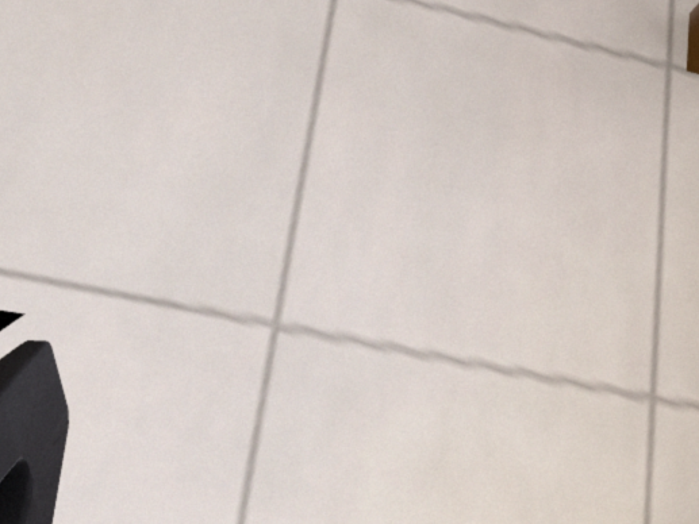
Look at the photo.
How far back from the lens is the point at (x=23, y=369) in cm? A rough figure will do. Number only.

12

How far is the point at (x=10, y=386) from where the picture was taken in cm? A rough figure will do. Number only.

12

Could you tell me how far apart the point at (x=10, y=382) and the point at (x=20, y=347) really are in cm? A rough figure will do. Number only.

1

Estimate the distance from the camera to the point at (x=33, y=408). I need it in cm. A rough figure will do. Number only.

13

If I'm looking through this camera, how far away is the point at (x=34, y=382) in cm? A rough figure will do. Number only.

13

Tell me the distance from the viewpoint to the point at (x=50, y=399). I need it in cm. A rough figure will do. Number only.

13

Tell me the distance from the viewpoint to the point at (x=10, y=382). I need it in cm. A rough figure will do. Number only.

12

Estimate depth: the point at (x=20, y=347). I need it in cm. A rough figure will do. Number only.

13

